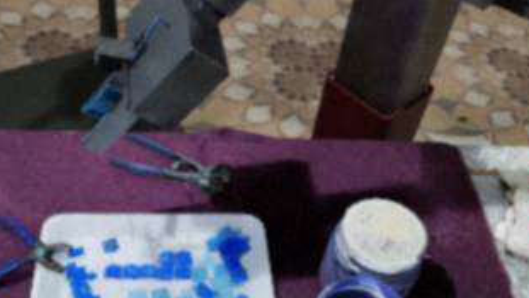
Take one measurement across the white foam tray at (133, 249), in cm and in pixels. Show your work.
Actual span ≈ 28.2 cm
Edge pixels: (34, 270), (270, 270)
Span in the image = 270 - 34 = 236 px
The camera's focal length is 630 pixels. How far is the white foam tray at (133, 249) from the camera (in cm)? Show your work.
Distance = focal length × actual span / span in the image = 630 × 28.2 / 236 = 75.3 cm
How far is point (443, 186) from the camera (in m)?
0.934
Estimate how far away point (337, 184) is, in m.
0.912
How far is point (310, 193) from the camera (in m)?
0.895
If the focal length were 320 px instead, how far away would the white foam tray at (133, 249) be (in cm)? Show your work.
Distance = focal length × actual span / span in the image = 320 × 28.2 / 236 = 38.2 cm
